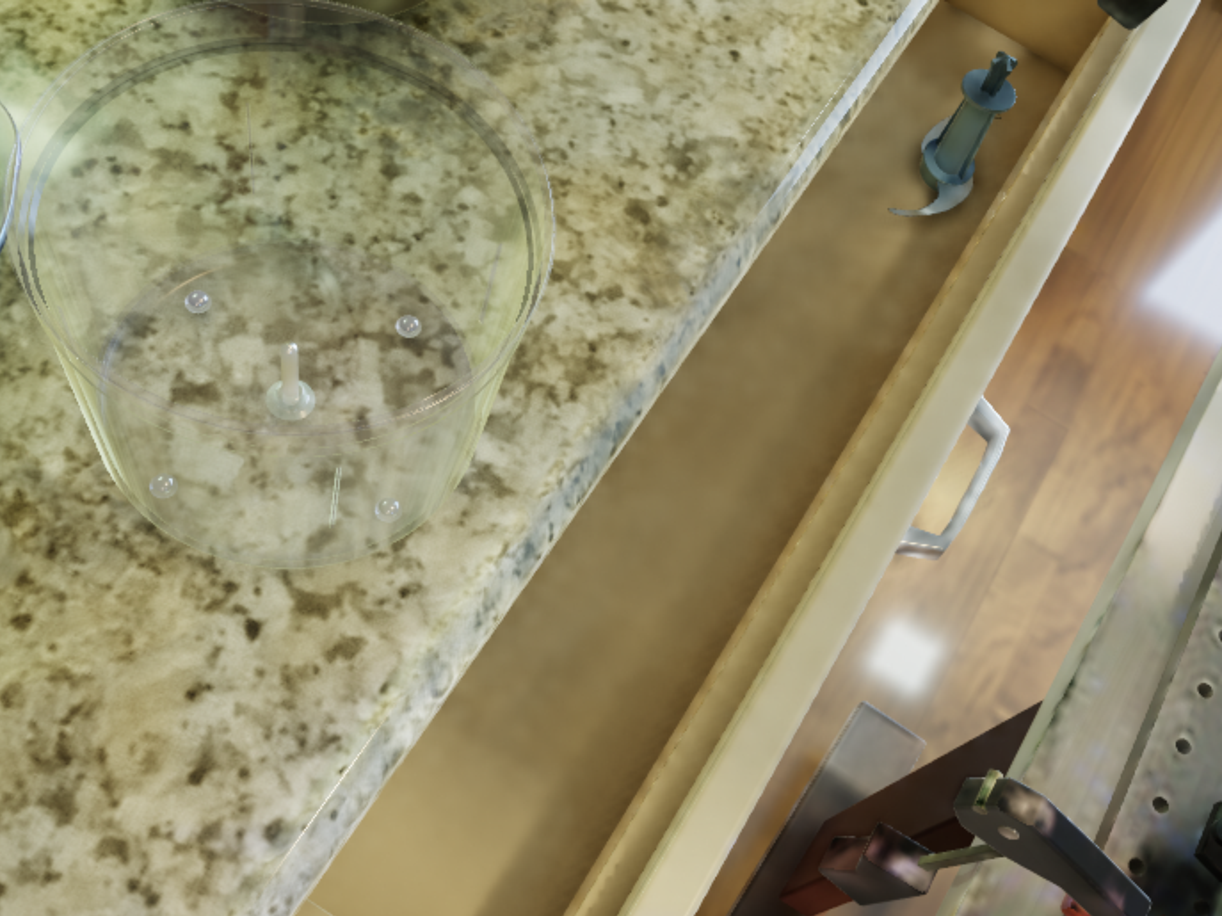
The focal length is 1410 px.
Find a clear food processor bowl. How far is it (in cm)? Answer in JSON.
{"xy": [265, 337], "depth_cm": 45.1}
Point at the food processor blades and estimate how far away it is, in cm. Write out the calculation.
Position in the image: (973, 112)
Endpoints: (921, 215), (1004, 52)
Span in pixels = sqrt((1004 - 921)**2 + (215 - 52)**2) = 183 px
True span ~ 8.4 cm
Depth = focal length * true span / span in pixels = 1410 * 8.4 / 183 = 64.7 cm
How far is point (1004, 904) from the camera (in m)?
0.48
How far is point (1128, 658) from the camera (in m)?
0.54
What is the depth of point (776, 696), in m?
0.48
